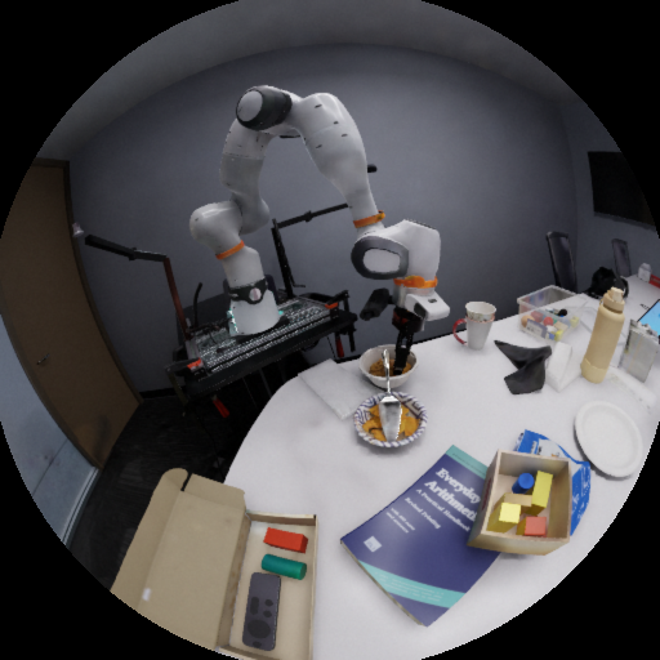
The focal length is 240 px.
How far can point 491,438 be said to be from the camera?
1.162 feet

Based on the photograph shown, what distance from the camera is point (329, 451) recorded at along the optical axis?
428 mm

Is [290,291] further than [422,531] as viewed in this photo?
Yes

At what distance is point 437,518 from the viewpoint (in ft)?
0.754

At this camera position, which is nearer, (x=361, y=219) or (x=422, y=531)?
(x=422, y=531)

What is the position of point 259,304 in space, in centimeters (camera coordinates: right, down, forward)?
(-20.0, -7.1, 64.7)

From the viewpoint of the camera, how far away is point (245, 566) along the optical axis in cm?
21.6

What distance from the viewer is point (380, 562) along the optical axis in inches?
7.53

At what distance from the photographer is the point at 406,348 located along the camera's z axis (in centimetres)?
47.1

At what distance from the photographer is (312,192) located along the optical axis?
139.2 cm

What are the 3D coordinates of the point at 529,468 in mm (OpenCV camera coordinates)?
(296, 206, 217)

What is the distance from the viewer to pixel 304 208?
1.433 m

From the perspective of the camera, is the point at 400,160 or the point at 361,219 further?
the point at 400,160

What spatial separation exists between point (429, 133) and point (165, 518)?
2.284 m

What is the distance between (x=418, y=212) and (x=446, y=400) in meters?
1.497

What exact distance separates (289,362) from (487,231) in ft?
6.372

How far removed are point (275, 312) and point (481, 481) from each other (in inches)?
26.15
